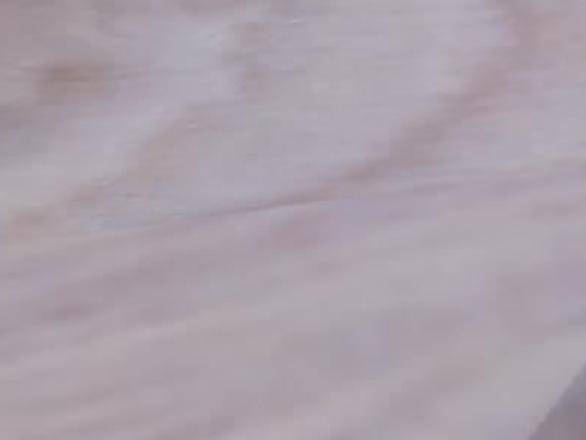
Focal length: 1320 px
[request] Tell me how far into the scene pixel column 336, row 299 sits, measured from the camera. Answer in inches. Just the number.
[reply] 6.7
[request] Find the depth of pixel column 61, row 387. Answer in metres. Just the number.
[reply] 0.170
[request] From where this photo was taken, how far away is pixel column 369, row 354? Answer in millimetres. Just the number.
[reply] 168
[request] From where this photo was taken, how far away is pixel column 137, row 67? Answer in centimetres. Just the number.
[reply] 17.5
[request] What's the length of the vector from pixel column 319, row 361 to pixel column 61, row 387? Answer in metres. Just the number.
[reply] 0.033
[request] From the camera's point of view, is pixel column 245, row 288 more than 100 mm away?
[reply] yes
